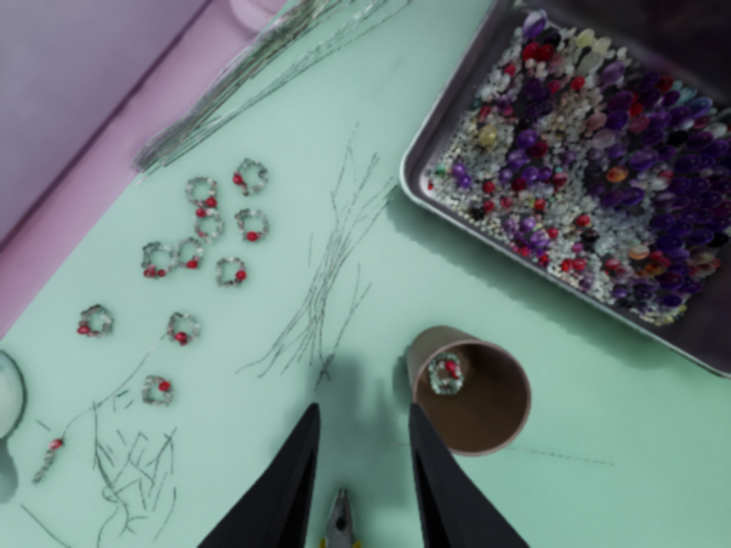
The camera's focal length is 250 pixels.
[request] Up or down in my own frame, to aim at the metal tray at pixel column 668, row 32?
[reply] Up
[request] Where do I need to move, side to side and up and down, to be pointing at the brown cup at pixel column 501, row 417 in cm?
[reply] 8.2 cm right; 4.5 cm down
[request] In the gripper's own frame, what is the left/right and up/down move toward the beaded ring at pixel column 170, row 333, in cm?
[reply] 15.8 cm left; 3.3 cm down
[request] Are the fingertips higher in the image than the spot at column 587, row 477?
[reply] Yes
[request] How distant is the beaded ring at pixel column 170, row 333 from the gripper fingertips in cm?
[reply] 18.7 cm
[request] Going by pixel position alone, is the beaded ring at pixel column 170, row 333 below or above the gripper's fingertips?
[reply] Above
